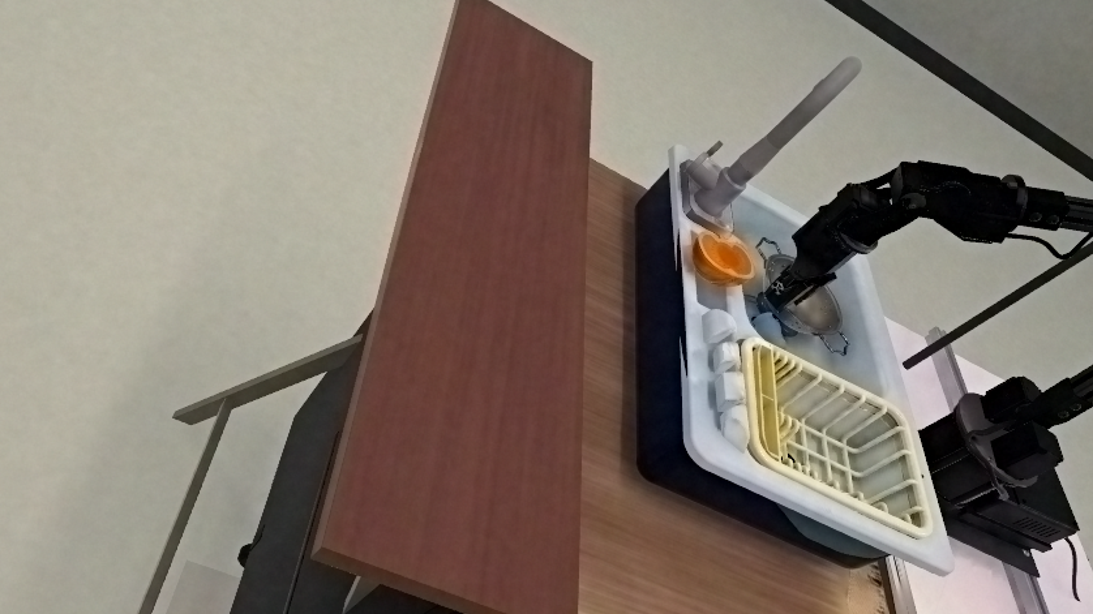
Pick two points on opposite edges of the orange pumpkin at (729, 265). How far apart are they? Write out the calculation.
Real size ≈ 5.8 cm
Edges: (692, 248), (752, 276)
Apparent size = √((752 − 692)² + (276 − 248)²) = 66 px
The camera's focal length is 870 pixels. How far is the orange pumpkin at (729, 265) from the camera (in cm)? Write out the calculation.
Depth = focal length × real size ÷ apparent size = 870 × 5.8 ÷ 66 = 76.5 cm
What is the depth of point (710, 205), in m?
0.817
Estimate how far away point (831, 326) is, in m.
0.887
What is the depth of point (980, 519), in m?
0.920
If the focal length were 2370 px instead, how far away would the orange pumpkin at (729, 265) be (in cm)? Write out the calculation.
Depth = focal length × real size ÷ apparent size = 2370 × 5.8 ÷ 66 = 208.3 cm
